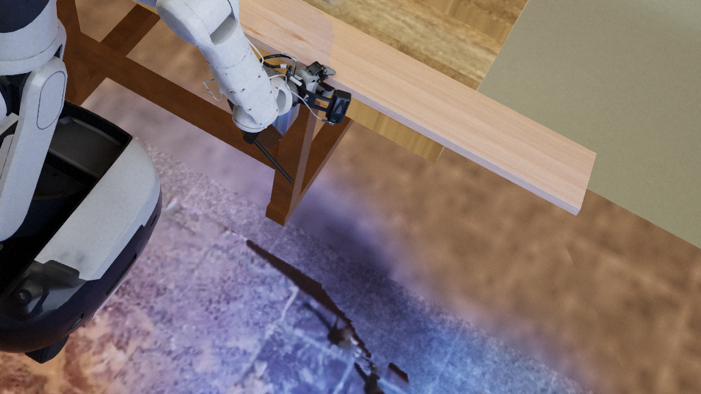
### What's the camera-distance offset of the wooden plank at 552,155 beyond point 262,92?
A) 0.45 meters
B) 0.22 meters
C) 0.32 meters
C)

### How far is point 82,206 away from the wooden plank at 552,155?
A) 6.77 meters
B) 3.86 meters
C) 1.25 meters
D) 2.19 meters
C)

### What's the camera's distance to point 82,206?
A) 0.54 meters
B) 1.09 meters
C) 2.21 meters
C)

### What's the distance to point 273,74 from the camera position?
A) 1.04 meters
B) 1.91 meters
B)

